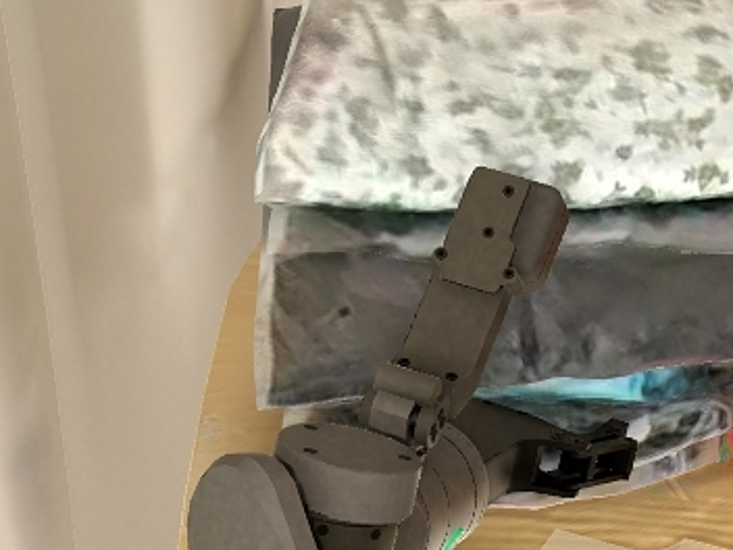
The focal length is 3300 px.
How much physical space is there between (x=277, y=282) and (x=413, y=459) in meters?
0.417

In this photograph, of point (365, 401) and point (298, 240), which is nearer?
point (365, 401)

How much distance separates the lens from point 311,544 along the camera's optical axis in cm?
122.4

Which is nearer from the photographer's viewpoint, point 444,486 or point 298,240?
point 444,486

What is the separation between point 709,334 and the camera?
1633mm

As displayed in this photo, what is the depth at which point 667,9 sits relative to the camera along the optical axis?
174.2 centimetres

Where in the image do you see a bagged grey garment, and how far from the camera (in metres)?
(584, 232), 1.665 metres

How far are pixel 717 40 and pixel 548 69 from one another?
0.292ft

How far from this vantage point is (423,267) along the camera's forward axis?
168.0 centimetres

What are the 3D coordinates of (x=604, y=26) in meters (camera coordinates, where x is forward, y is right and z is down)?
(1.737, 0.126, -0.131)

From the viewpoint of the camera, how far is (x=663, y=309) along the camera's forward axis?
164.6 centimetres

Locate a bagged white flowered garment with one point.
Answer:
(513,78)

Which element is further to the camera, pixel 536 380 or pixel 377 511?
pixel 536 380

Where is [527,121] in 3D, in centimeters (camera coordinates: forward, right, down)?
(169.7, 8.3, -7.9)

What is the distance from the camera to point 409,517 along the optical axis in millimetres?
1307

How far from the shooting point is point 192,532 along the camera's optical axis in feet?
4.134

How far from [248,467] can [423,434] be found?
10.5cm

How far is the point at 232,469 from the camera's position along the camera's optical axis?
1.241 metres

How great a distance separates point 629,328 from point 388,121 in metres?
0.173
